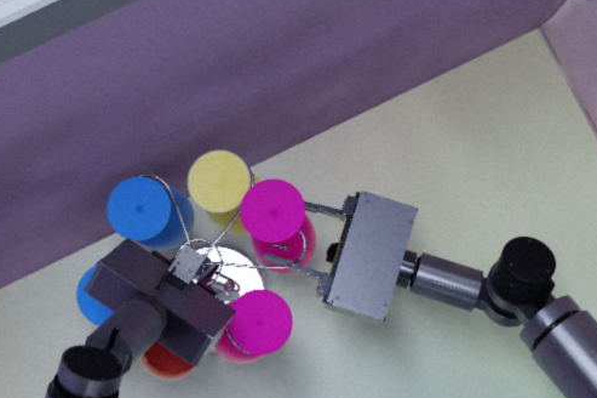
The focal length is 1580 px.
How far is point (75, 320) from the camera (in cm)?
214.2
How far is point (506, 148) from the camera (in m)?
2.221
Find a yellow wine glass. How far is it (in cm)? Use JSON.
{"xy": [212, 170], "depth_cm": 186.7}
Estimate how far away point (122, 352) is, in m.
1.580
